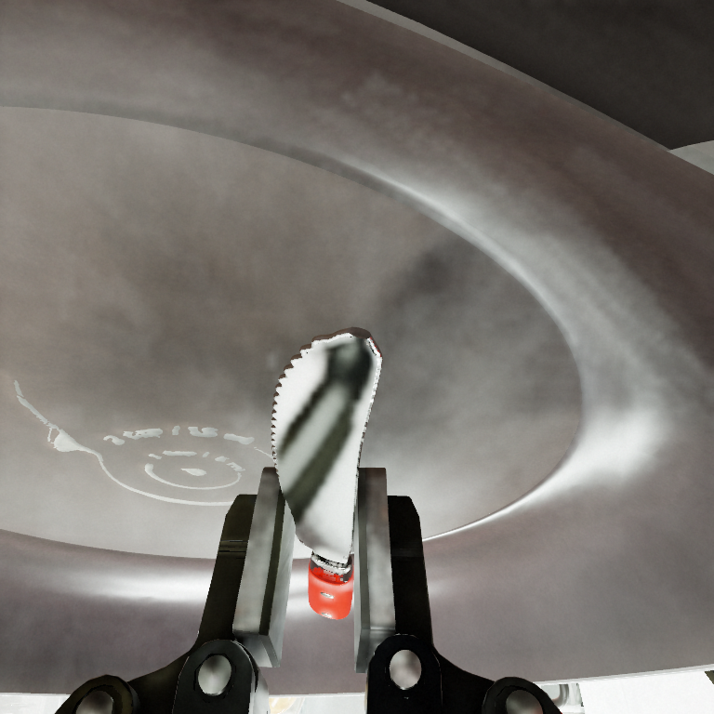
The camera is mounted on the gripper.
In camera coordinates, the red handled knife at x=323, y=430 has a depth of 76 millimetres.
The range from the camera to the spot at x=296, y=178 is 75 millimetres.
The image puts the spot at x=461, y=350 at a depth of 110 millimetres.
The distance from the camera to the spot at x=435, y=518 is 200 millimetres.
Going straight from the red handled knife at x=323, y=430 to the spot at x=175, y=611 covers 228 millimetres.
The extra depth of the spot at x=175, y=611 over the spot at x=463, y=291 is 159 millimetres.
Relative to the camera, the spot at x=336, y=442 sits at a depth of 78 millimetres.
